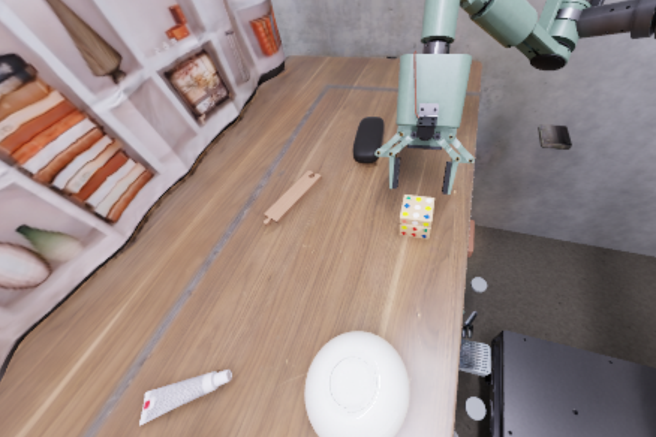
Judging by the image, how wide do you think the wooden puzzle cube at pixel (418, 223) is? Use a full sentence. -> For the wooden puzzle cube at pixel (418, 223), the width is 5.6 centimeters.
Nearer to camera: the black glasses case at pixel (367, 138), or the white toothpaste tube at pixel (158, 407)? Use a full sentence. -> Weighing the black glasses case at pixel (367, 138) against the white toothpaste tube at pixel (158, 407) for camera distance, the nearer is the white toothpaste tube.
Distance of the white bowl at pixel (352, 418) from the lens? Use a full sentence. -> Measured from the camera, the white bowl at pixel (352, 418) is 29.6 centimeters away.
